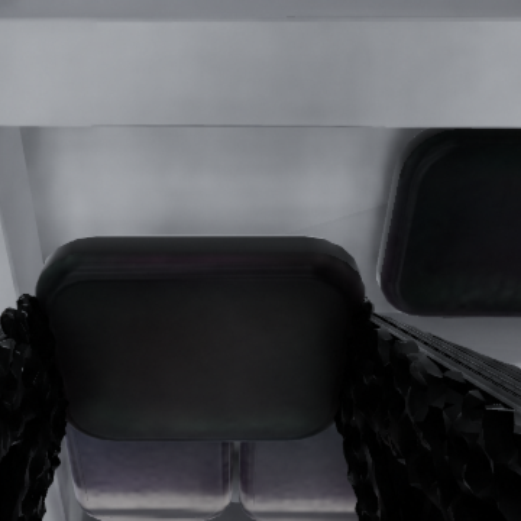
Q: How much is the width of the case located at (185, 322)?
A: About 4.1 cm
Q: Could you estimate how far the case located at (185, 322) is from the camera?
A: About 8.4 cm
